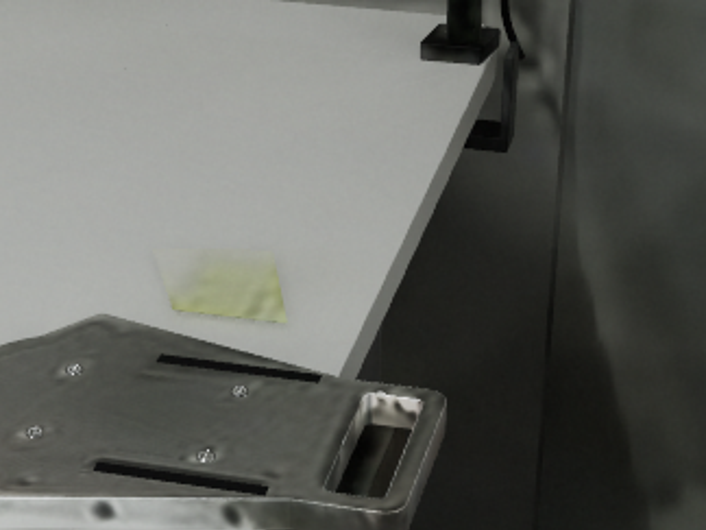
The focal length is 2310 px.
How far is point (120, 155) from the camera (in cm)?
157.7
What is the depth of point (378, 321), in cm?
141.7
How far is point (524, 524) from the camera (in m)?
1.971
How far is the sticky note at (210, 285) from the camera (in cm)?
142.6
